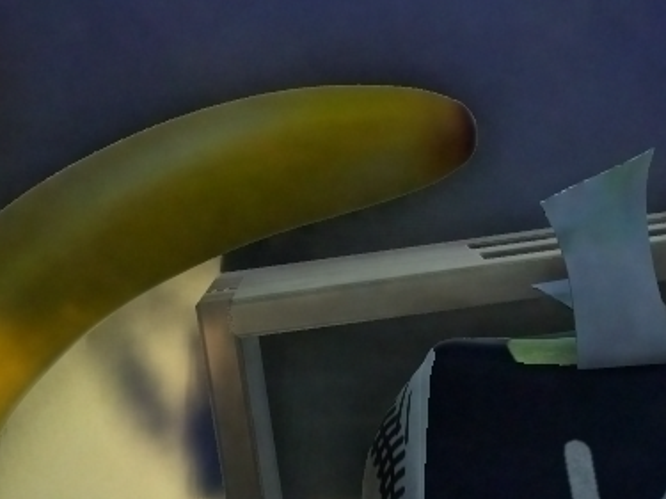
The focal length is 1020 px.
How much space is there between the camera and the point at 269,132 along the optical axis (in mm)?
239

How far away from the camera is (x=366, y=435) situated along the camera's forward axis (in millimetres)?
272

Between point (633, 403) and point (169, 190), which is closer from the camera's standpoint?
point (633, 403)

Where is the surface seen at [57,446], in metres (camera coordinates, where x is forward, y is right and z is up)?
(0.277, -0.076, -0.055)

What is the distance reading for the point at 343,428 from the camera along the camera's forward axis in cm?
27.2

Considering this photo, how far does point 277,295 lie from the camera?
0.220 m

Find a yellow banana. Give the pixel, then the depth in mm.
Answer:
(192, 212), 236 mm

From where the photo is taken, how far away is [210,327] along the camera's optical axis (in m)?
0.221

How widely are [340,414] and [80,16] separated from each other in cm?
12.5

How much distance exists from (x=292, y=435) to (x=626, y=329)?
0.112m

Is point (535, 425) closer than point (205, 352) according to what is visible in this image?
Yes

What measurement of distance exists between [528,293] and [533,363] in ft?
0.099

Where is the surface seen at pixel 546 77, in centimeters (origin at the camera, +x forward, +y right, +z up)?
(26.8, 5.5, 4.5)

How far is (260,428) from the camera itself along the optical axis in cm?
23.7

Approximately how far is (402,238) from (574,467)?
9.5cm

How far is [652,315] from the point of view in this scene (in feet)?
0.616

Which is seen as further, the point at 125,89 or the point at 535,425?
the point at 125,89

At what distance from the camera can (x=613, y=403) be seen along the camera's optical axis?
0.192m
